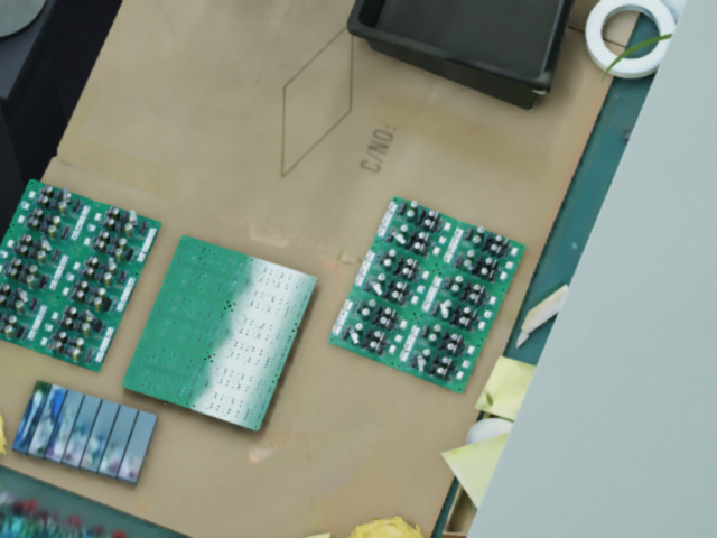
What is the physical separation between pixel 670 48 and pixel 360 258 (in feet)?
3.255

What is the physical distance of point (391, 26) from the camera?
423.0 centimetres

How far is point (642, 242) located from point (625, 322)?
8.1 cm

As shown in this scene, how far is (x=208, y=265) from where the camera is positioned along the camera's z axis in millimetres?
4093

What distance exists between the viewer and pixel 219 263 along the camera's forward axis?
4.093 m

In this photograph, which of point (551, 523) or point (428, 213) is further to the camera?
point (428, 213)

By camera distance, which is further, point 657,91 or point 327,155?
point 327,155

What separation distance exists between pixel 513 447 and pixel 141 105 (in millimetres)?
1285

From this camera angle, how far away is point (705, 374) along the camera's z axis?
10.044ft

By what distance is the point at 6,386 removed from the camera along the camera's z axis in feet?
13.326

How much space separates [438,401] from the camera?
159.14 inches

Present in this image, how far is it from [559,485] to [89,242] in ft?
4.047

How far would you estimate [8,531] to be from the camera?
4000mm

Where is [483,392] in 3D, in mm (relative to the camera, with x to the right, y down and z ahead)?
(148, 147, 4007)

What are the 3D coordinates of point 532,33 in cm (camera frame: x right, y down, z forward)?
(21.8, -29.5, 422.3)

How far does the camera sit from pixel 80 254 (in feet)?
13.525

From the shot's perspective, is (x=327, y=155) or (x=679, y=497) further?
(x=327, y=155)

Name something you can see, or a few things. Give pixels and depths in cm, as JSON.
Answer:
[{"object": "green circuit board", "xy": [47, 219], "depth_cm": 414.0}]
